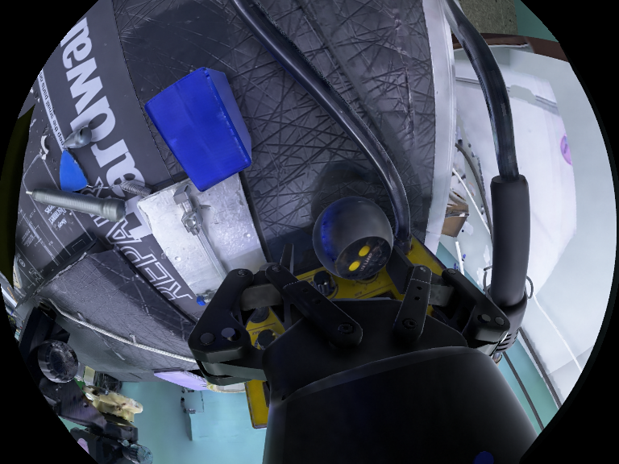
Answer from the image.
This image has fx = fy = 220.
- camera to the blue pry pick at pixel [76, 180] distance pls
Round it.
- 9 centimetres
- Range to the dark rounded uv lamp at pixel [355, 226]? Round it.
- 14 centimetres
- Could you tell me how far apart the blue block at pixel [191, 130] and the black heat gun hose at pixel [369, 142] really are? Round it.
- 10 centimetres
- How far is the surface at [161, 348] beyond the black heat gun hose at pixel [369, 142] as seen from the camera? Round it.
- 9 centimetres
- am i right that the flat lilac panel at pixel [179, 374] is further from camera than the blue block at pixel [191, 130]
Answer yes or no.
- Yes
- Is the surface at [75, 300] at less than 32 centimetres from the camera? Answer yes or no.
- Yes
- Find the depth of the surface at [250, 297]. Round it.
- 11 centimetres
